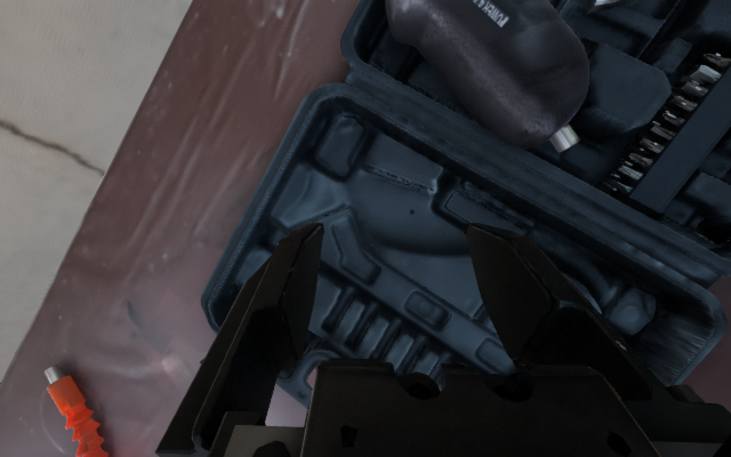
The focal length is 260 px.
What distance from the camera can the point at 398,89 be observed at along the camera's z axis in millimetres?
149

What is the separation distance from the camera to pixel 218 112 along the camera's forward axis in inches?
7.78

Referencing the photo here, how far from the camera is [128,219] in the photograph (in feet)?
0.72

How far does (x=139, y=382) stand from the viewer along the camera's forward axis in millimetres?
226

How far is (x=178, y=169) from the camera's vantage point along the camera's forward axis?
207 millimetres

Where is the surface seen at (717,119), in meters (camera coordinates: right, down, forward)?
(0.172, -0.053, 0.124)

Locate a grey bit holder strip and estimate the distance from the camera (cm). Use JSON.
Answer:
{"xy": [679, 153], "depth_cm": 12.8}

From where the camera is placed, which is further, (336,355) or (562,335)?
(336,355)

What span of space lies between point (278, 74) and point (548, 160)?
19.2 cm

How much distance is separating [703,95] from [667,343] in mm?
129

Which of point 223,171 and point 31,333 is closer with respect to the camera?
point 223,171

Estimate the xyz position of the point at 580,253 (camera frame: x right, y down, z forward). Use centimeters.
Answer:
(13.1, 1.5, 15.5)

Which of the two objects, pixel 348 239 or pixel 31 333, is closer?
pixel 348 239

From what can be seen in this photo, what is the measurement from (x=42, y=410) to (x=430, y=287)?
1.297 ft

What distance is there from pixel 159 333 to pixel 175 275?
54mm

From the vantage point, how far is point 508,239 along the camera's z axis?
7.9cm

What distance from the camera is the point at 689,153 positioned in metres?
0.13

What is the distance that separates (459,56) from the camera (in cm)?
12.9

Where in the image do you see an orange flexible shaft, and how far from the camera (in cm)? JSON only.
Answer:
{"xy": [58, 392], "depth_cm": 22.6}
